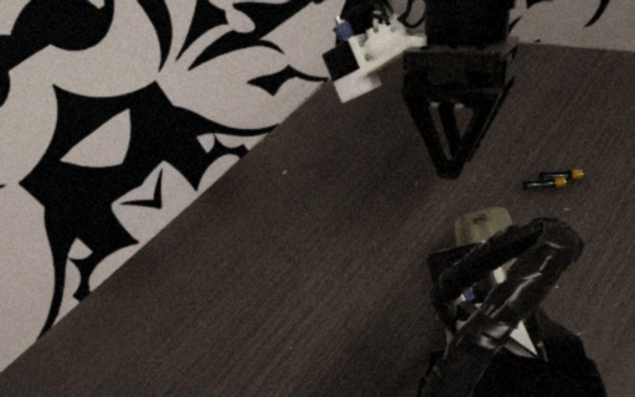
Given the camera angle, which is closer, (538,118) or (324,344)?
(324,344)

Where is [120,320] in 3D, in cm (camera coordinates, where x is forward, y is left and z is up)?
(59.6, 26.2, -16.3)

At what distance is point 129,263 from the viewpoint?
26.60 inches

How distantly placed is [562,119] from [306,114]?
0.400 metres

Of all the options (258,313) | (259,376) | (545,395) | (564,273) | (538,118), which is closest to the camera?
(545,395)

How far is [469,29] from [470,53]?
2.7cm

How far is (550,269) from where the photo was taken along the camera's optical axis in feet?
0.379

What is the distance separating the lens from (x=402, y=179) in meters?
0.596

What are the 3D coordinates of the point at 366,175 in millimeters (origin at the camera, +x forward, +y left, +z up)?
(626, -68, 32)

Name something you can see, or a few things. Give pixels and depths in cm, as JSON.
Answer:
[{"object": "remote control", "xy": [502, 216], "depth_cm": 40.0}]

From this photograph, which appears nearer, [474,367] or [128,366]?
[474,367]

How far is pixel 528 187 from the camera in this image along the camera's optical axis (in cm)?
51.0

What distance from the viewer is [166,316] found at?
1.877 feet

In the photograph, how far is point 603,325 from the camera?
389 mm

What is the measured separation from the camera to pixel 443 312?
0.209 metres

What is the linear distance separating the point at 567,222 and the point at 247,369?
0.415 m

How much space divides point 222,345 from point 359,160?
31.4cm

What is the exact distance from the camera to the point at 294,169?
2.273 feet
